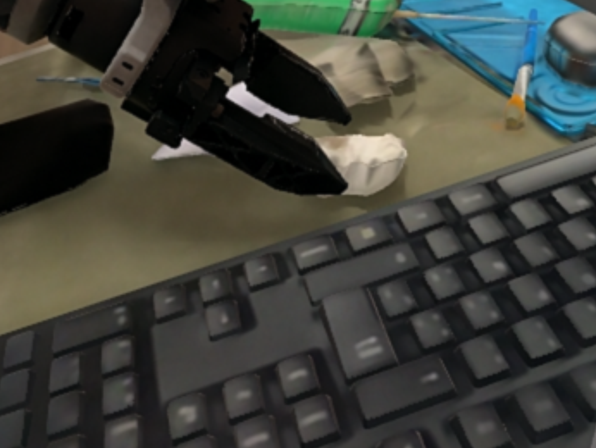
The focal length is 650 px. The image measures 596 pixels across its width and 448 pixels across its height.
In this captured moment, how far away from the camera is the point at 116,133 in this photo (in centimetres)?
40.2

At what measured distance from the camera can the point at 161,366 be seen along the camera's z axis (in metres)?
0.252

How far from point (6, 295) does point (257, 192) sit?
130mm

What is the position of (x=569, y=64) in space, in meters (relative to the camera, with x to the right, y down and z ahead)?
(0.150, -0.088, 0.353)

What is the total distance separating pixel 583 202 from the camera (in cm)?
27.2

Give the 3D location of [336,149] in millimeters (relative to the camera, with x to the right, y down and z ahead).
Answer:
(19, -36, 313)

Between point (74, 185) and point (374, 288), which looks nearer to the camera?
point (374, 288)

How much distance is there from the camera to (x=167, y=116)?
26.7 centimetres

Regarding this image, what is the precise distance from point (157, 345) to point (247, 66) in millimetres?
115

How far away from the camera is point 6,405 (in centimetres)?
24.8

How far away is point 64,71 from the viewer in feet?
1.560

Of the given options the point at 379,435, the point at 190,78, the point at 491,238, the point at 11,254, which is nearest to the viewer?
the point at 379,435

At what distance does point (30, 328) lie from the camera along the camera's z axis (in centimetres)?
28.2

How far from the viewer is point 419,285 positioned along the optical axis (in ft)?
0.848

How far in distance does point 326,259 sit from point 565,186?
10.8 cm

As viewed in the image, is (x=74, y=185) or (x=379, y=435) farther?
(x=74, y=185)

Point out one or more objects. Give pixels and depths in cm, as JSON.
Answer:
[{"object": "grey computer mouse", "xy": [588, 59], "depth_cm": 34.5}, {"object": "blue brush", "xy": [515, 107], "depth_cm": 33.7}]
